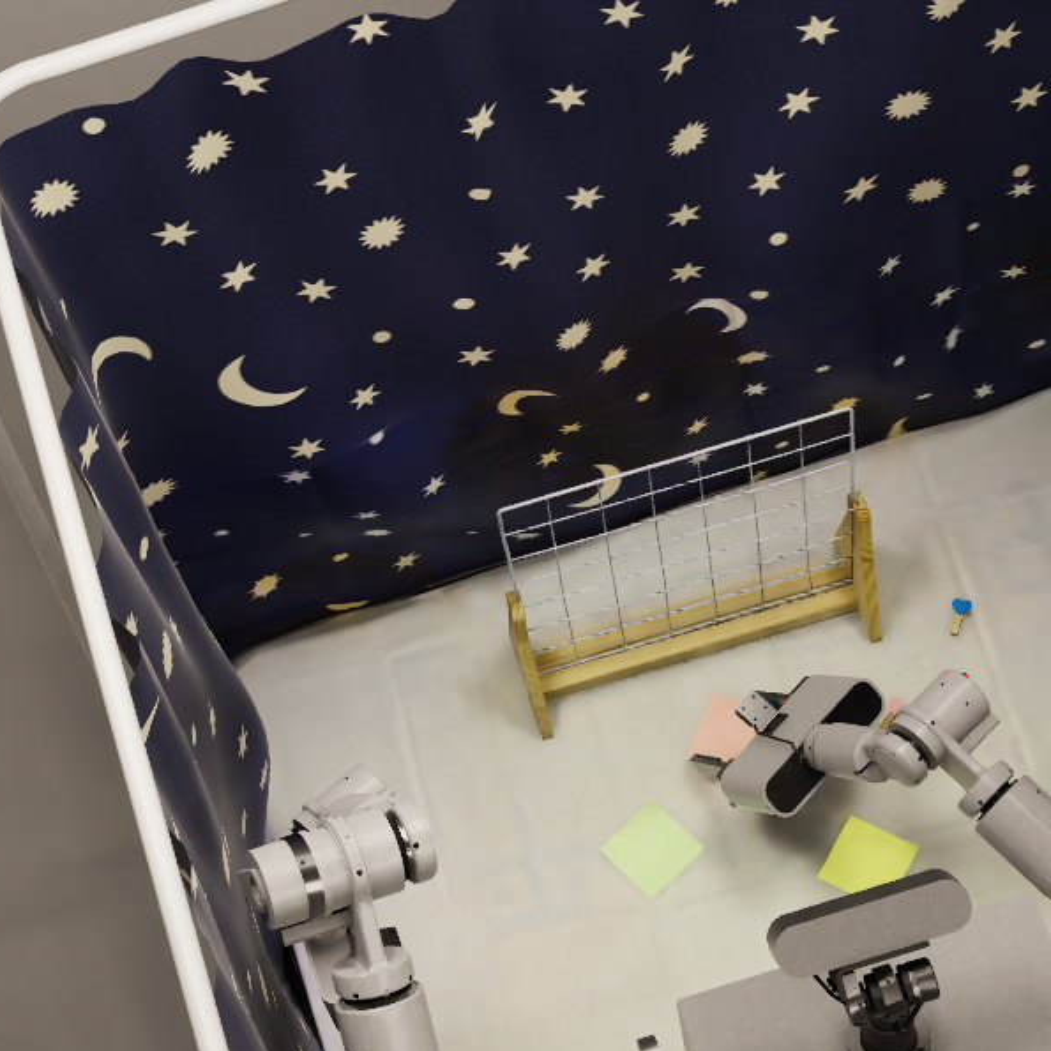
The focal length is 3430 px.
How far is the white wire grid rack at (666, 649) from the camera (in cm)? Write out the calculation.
Real size ~ 37.3 cm
Edge pixels: (519, 667), (874, 563)
Size in the image = sqrt((874 - 519)**2 + (667 - 563)**2) = 370 px
Distance from the camera = focal length * real size / size in the image = 3430 * 37.3 / 370 = 345.8 cm
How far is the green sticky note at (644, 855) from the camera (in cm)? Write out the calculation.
Real size ~ 7.6 cm
Edge pixels: (625, 875), (677, 823)
Size in the image = sqrt((677 - 625)**2 + (875 - 823)**2) = 74 px
Distance from the camera = focal length * real size / size in the image = 3430 * 7.6 / 74 = 352.3 cm
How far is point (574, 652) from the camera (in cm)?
356.6
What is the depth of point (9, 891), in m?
4.382
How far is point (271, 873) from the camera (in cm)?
266.4
